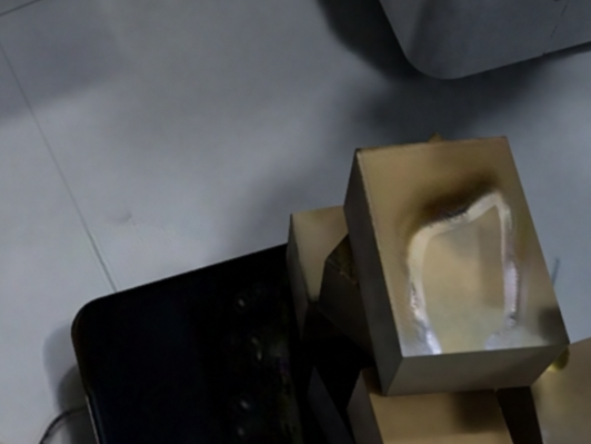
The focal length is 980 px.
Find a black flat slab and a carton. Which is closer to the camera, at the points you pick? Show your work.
Black flat slab: pixel (191, 381), depth ~ 92.9 cm
Carton: pixel (431, 292), depth ~ 63.0 cm
Depths: 63.0 < 92.9
Answer: carton
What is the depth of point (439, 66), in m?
1.114
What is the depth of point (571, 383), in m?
0.703
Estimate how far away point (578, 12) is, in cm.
108.1
